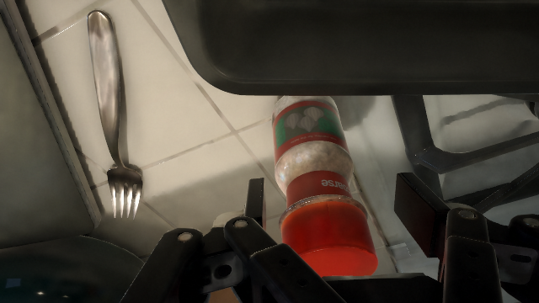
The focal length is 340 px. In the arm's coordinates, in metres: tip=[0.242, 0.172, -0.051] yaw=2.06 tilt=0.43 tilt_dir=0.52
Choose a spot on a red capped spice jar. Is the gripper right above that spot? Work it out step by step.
Red capped spice jar: pixel (306, 176)
Spot straight below the gripper: (324, 173)
Error right in the picture ≈ -0.010 m
Error up in the picture ≈ 0.001 m
Picture right, in the arm's axes = (cos(yaw), sin(yaw)) = (cos(2.06), sin(2.06)) = (-0.470, 0.883)
Picture up, in the arm's axes = (-sin(yaw), cos(yaw)) = (-0.883, -0.470)
Move = error right * picture right + error up * picture up = -0.010 * (-0.470, 0.883) + 0.001 * (-0.883, -0.470) = (0.004, -0.009) m
New position = tip + move = (0.242, 0.172) + (0.004, -0.009) = (0.246, 0.163) m
Length of the move = sqrt(0.004^2 + (-0.009)^2) = 0.010 m
Lined up (within 0.02 m)? 0.010 < 0.02, so yes
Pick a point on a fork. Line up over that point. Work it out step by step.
Fork: pixel (97, 29)
Spot straight below the gripper: (324, 173)
Error right in the picture ≈ -0.118 m
Error up in the picture ≈ 0.053 m
Picture right, in the arm's axes = (cos(yaw), sin(yaw)) = (cos(2.06), sin(2.06)) = (-0.470, 0.883)
Picture up, in the arm's axes = (-sin(yaw), cos(yaw)) = (-0.883, -0.470)
Move = error right * picture right + error up * picture up = -0.118 * (-0.470, 0.883) + 0.053 * (-0.883, -0.470) = (0.009, -0.129) m
New position = tip + move = (0.242, 0.172) + (0.009, -0.129) = (0.251, 0.043) m
Length of the move = sqrt(0.009^2 + (-0.129)^2) = 0.129 m
Already lined up (within 0.02 m)? 0.129 >= 0.02, so no
